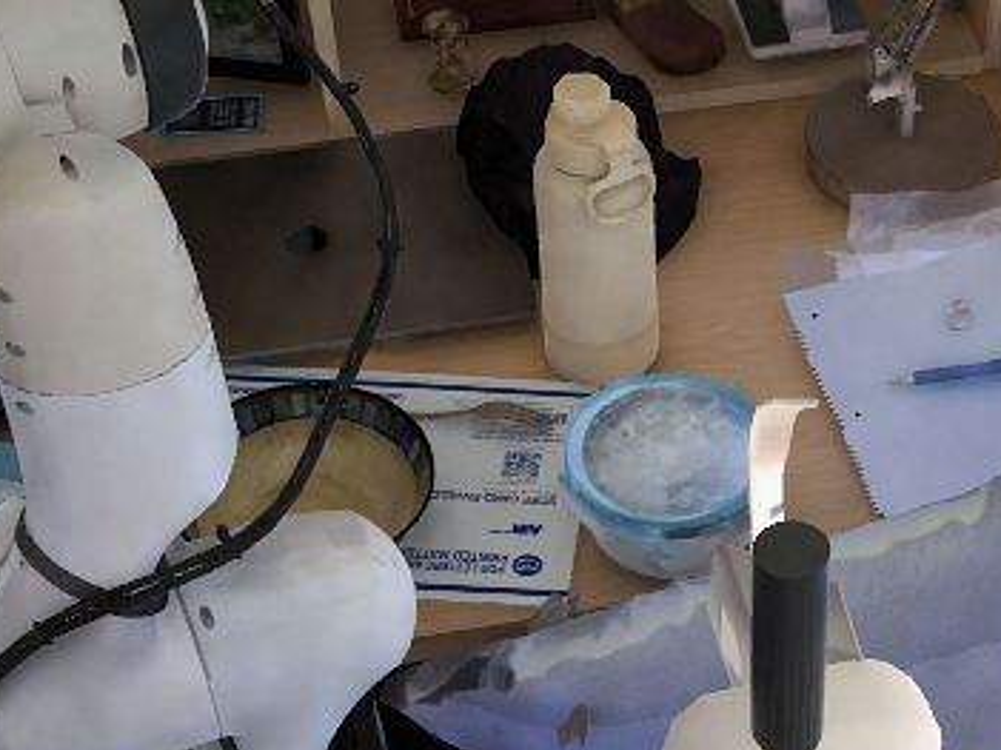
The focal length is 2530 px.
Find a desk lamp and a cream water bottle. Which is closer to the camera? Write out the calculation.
Desk lamp: pixel (876, 124), depth ≈ 222.2 cm
Cream water bottle: pixel (583, 260), depth ≈ 194.6 cm
Compare the depths: 194.6 < 222.2
Answer: cream water bottle
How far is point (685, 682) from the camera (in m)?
1.728
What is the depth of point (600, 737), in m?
1.759
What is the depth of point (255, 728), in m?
1.406
